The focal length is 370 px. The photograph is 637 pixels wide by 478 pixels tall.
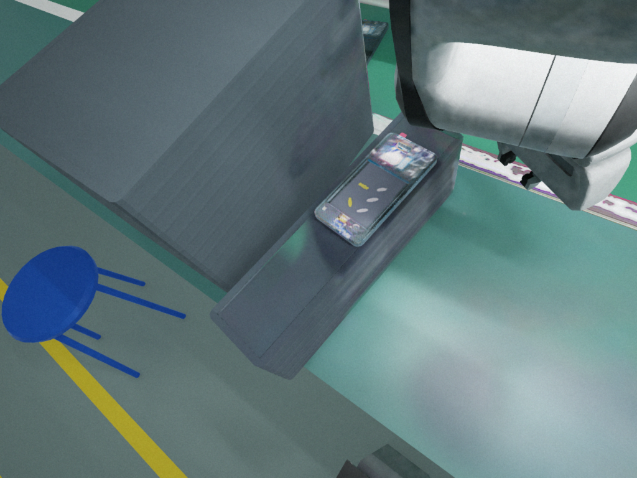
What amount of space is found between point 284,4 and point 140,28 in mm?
198

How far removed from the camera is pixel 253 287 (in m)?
0.51

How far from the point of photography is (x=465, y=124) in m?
0.29

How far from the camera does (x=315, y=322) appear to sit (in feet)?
1.67

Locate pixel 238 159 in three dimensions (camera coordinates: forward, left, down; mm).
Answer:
(467, 100, -100)

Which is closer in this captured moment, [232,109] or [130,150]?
[130,150]

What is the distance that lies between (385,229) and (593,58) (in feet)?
1.29

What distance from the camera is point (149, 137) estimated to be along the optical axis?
390 millimetres

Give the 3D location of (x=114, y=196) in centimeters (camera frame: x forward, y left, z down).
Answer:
(36.1, 19.7, -4.1)

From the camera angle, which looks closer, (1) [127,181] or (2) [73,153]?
(1) [127,181]

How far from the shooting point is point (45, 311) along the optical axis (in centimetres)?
109.2

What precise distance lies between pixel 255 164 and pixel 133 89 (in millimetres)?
163

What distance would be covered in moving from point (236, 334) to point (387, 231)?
0.24 meters

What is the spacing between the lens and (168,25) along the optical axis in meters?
0.48

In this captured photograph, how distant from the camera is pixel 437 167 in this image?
1.739ft

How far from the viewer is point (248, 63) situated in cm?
41.2

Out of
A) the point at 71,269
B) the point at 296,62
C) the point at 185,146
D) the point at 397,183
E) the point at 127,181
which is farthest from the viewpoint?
the point at 71,269

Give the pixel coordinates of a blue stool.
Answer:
(53, 302)

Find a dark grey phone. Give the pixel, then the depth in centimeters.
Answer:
(398,172), 52.7 centimeters
